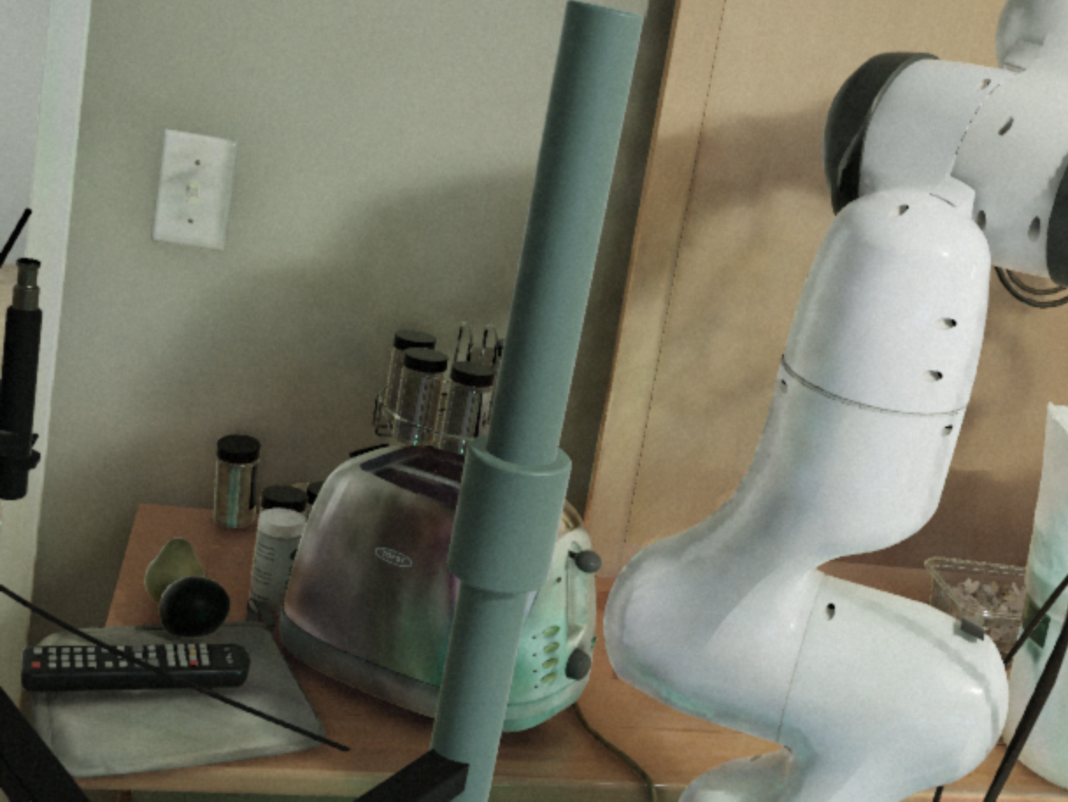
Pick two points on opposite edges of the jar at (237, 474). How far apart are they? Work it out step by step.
Physical span ≈ 9.8 cm
Edge pixels: (235, 528), (239, 435)
Span in the image = √((239 - 235)² + (528 - 435)²) = 93 px
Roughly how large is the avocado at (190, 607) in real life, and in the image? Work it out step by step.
Physical span ≈ 5.8 cm
Edge pixels: (157, 607), (229, 607)
Span in the image = 229 - 157 = 72 px
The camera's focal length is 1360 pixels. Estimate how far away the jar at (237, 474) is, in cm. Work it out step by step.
Distance from the camera = focal length · physical span / span in the image = 1360 · 9.8 / 93 = 143.3 cm
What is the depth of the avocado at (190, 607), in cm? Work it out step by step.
Distance from the camera = focal length · physical span / span in the image = 1360 · 5.8 / 72 = 109.6 cm
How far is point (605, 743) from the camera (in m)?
1.16
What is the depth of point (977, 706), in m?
0.80
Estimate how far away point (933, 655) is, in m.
0.81
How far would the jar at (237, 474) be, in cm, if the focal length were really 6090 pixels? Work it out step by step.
Distance from the camera = focal length · physical span / span in the image = 6090 · 9.8 / 93 = 641.7 cm
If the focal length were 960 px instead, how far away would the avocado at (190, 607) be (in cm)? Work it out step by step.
Distance from the camera = focal length · physical span / span in the image = 960 · 5.8 / 72 = 77.3 cm
